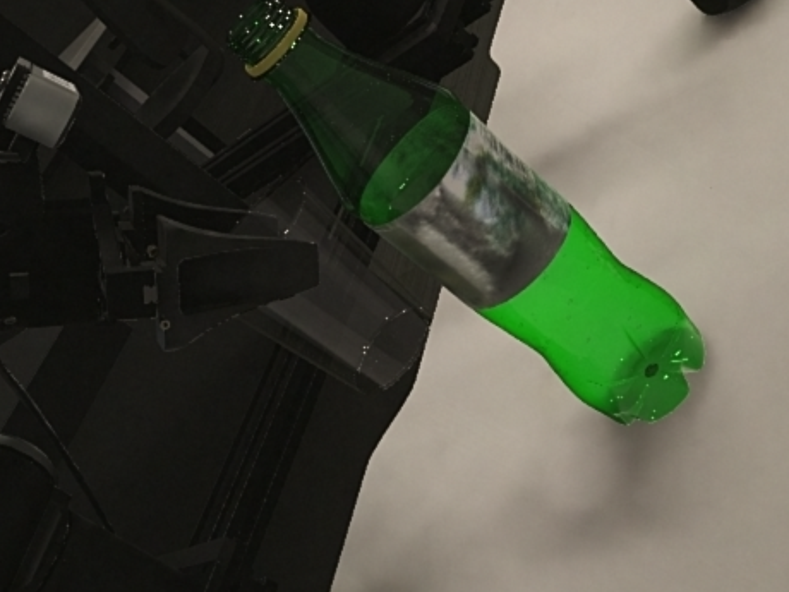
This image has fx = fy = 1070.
Input: Any idea how wide the green soda bottle near x=628, y=344 is? (Unit: centimeters) A rough figure will do.
Output: 6 centimeters
Input: the depth at the green soda bottle near x=628, y=344? (Unit: centimeters) A rough figure will do.
Output: Somewhere near 45 centimeters.
